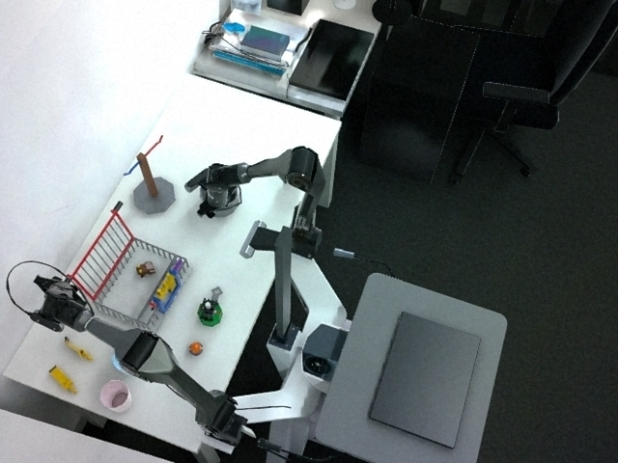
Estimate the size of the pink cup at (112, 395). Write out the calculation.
Real size ≈ 8.4 cm
Endpoints: (99, 395), (131, 395)
Size in pixels = 131 - 99 = 32 px
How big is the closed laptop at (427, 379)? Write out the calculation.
Real size ≈ 31.7 cm
Endpoints: (411, 433), (445, 326)
Size in pixels = √((445 - 411)² + (433 - 326)²) = 112 px
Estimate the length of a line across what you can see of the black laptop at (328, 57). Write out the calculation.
Real size ≈ 22.6 cm
Endpoints: (305, 47), (358, 70)
Size in pixels = √((358 - 305)² + (70 - 47)²) = 58 px
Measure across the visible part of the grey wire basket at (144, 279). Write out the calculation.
Real size ≈ 28.9 cm
Endpoints: (92, 244), (174, 299)
Size in pixels = √((174 - 92)² + (299 - 244)²) = 99 px
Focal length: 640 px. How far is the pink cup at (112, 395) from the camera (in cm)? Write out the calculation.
Distance from the camera = focal length · real size / size in pixels = 640 · 8.4 / 32 = 168.0 cm
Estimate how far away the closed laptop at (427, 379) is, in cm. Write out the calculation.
Distance from the camera = focal length · real size / size in pixels = 640 · 31.7 / 112 = 181.1 cm
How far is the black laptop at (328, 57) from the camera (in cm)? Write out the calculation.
Distance from the camera = focal length · real size / size in pixels = 640 · 22.6 / 58 = 249.4 cm
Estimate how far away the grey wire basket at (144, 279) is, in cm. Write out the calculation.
Distance from the camera = focal length · real size / size in pixels = 640 · 28.9 / 99 = 186.8 cm
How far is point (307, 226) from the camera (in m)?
1.83
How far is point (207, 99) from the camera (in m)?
2.31
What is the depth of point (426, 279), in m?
2.81
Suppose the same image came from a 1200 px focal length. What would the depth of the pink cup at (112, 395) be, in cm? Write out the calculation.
Distance from the camera = focal length · real size / size in pixels = 1200 · 8.4 / 32 = 315.0 cm
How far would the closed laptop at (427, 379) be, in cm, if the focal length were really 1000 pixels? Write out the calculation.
Distance from the camera = focal length · real size / size in pixels = 1000 · 31.7 / 112 = 283.0 cm
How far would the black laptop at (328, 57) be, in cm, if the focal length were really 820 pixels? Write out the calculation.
Distance from the camera = focal length · real size / size in pixels = 820 · 22.6 / 58 = 319.5 cm
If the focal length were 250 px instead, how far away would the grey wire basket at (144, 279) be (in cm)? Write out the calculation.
Distance from the camera = focal length · real size / size in pixels = 250 · 28.9 / 99 = 73.0 cm
